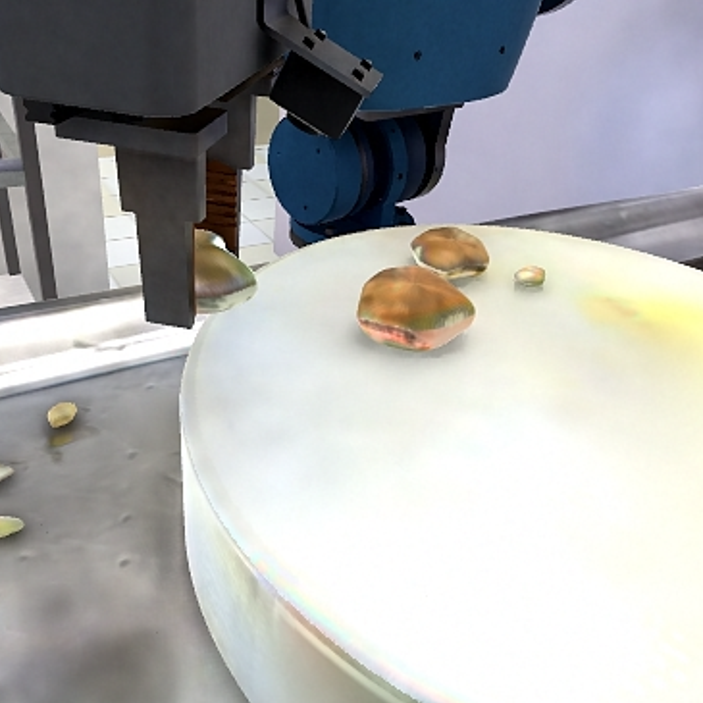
the surface at (139,472) camera range (centimeters) = 36.2
spatial distance the surface at (355,24) to the surface at (289,702) (centimeters) = 41.0
range to the surface at (474,619) (centimeters) = 21.2
